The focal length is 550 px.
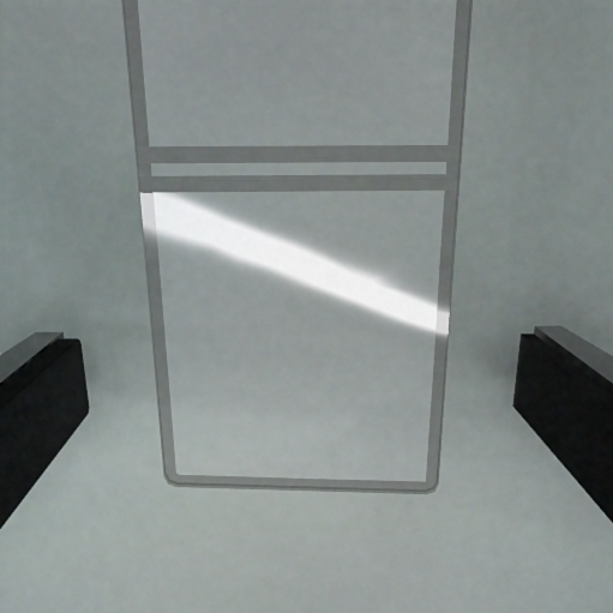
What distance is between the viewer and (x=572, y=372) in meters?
0.068

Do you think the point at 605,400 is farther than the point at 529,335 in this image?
No

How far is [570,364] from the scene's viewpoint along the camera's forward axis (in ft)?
0.232

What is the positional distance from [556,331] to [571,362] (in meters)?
0.011

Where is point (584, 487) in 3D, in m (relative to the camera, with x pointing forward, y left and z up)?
(0.065, -0.033, -0.021)

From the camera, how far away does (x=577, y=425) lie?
6.6cm

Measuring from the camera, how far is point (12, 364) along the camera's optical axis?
2.75 inches

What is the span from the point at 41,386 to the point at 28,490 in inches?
0.48

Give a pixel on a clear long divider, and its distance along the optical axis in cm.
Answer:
[280, 152], 8.1 cm

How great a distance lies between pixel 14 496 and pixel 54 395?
0.047 ft

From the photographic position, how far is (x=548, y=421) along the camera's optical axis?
0.241 feet

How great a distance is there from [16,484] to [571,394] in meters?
0.067

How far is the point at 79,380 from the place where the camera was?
0.264 ft

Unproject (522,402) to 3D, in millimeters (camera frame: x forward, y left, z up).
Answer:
(82, -32, -14)

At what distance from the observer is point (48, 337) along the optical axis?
80 mm

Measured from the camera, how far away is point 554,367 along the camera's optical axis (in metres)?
0.072
